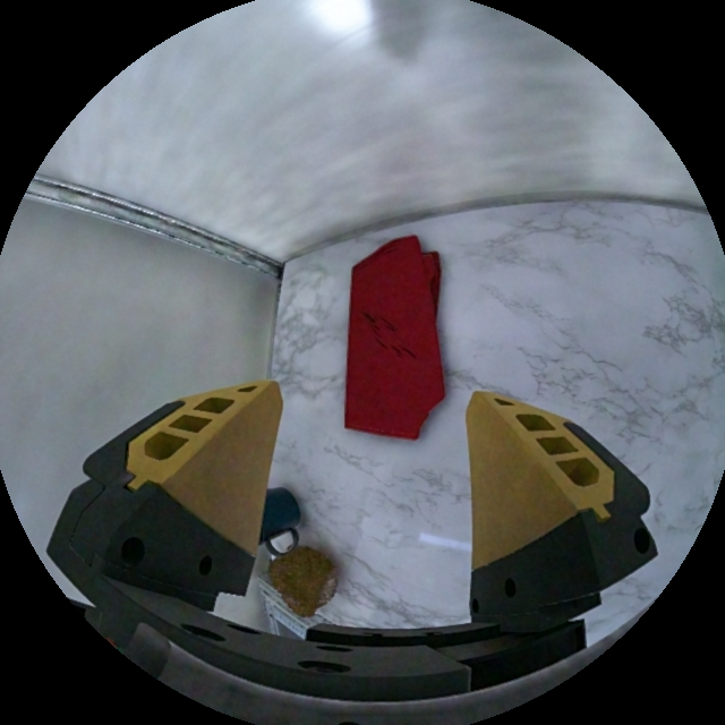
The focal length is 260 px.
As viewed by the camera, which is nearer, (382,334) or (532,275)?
(532,275)

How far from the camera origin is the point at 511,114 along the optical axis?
0.13 m

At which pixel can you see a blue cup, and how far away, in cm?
(284, 502), 36.2 cm

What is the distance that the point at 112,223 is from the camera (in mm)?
234

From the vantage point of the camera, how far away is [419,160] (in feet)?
0.73

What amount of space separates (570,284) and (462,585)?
375 millimetres

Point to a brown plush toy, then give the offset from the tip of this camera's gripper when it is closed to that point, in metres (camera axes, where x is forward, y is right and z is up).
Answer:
[304,590], offset (0.164, -0.087, -0.311)

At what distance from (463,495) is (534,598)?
25.2cm

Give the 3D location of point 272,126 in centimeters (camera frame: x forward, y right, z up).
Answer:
(17.5, -9.1, 23.9)

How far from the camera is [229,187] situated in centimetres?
26.3

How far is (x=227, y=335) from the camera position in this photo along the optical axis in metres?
0.45

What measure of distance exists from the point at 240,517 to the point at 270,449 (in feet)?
0.09

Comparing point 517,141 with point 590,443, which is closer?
point 590,443

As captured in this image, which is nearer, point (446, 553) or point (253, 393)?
point (253, 393)

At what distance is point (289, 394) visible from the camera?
420mm

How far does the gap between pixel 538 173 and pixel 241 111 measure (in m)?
0.33

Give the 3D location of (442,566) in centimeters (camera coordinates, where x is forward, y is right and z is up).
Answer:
(24.5, 10.0, -25.6)

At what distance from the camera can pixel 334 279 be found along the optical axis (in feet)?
1.29

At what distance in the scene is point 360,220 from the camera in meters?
0.36
